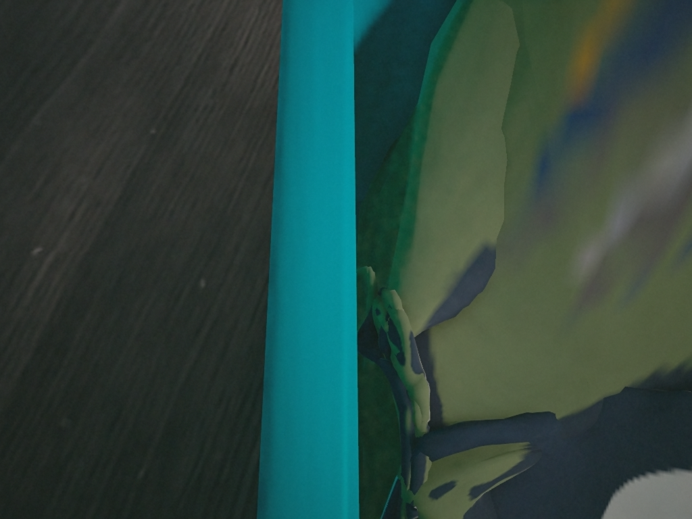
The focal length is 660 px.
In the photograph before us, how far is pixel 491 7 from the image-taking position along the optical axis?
0.487 feet

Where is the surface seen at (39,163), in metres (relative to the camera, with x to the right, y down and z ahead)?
(-0.092, -0.029, 0.198)

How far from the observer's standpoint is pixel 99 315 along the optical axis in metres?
0.185

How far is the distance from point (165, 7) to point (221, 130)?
0.177 feet

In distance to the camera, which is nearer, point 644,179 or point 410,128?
point 644,179

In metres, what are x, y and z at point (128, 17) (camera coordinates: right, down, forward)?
(-0.076, -0.085, 0.231)

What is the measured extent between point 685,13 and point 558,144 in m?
0.038

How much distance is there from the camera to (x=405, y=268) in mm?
126

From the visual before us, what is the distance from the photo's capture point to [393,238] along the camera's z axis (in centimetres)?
15.9

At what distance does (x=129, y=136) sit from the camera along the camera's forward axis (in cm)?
21.2

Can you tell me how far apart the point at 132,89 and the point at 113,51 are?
0.64 inches

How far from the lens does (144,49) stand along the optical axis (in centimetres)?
22.8

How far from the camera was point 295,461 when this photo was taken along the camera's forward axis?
82mm

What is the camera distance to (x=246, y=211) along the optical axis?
0.703ft

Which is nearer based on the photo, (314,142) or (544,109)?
(314,142)

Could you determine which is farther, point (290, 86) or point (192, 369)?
point (192, 369)

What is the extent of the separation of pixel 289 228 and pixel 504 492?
5.6 cm

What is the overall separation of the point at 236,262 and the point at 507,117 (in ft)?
0.329

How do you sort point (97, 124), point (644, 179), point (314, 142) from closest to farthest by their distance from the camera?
1. point (314, 142)
2. point (644, 179)
3. point (97, 124)

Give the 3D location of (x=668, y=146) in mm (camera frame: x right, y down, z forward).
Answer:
(63, -22, 129)

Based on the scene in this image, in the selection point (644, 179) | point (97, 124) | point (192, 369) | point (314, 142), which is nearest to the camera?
point (314, 142)

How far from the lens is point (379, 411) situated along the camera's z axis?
131mm

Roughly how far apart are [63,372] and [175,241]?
5.0 centimetres
